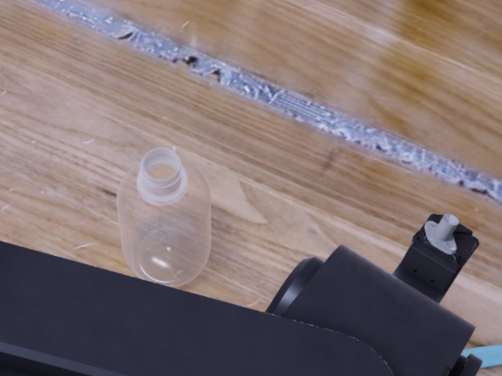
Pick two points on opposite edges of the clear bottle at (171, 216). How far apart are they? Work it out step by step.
Real size ≈ 6.1 cm
Edge pixels: (118, 220), (211, 214)
Size in pixels = √((211 - 118)² + (220 - 214)²) = 93 px
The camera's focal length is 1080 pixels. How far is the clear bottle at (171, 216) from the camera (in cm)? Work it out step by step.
Depth = focal length × real size / size in pixels = 1080 × 6.1 / 93 = 70.8 cm
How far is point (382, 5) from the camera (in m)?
0.892
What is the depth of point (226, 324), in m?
0.346
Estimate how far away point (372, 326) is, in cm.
37.6
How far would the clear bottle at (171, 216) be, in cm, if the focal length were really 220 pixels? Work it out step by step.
Depth = focal length × real size / size in pixels = 220 × 6.1 / 93 = 14.4 cm
